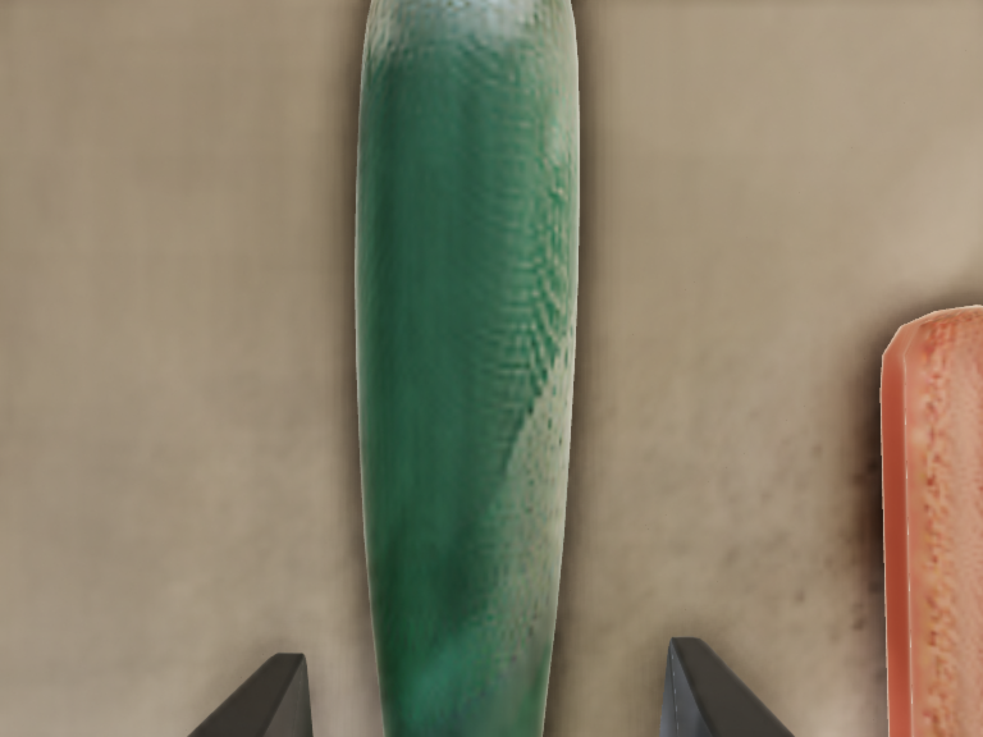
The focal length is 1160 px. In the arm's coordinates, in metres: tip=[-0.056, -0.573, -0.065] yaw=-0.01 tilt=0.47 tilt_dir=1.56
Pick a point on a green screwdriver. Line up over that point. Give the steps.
Green screwdriver: at (434, 251)
Spot straight below the gripper: (487, 667)
Offset right in the picture ≈ -0.004 m
Offset up in the picture ≈ 0.043 m
Picture right, in the arm's axes = (cos(yaw), sin(yaw)) = (cos(-0.01), sin(-0.01)) = (1.000, -0.010)
Picture up, in the arm's axes = (-sin(yaw), cos(yaw)) = (0.010, 1.000)
Move = offset right × picture right + offset up × picture up = -0.004 × (1.000, -0.010) + 0.043 × (0.010, 1.000) = (-0.004, 0.043) m
Target = tip + move = (-0.056, -0.573) + (-0.004, 0.043) = (-0.060, -0.530) m
Distance to move = √((-0.004)² + 0.043²) = 0.043 m
Lined up before the move (within 0.02 m)? 0.043 ≥ 0.02, so no
